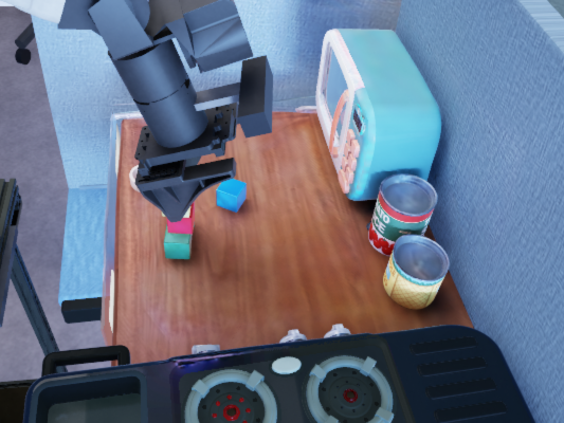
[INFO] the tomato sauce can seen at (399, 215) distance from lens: 68.3 centimeters
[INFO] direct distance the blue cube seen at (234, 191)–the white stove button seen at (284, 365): 25.4 centimeters
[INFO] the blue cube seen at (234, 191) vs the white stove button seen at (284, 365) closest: the white stove button
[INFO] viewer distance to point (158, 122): 55.8 centimeters
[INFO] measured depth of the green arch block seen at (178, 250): 69.7 centimeters
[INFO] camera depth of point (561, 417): 53.5 centimeters
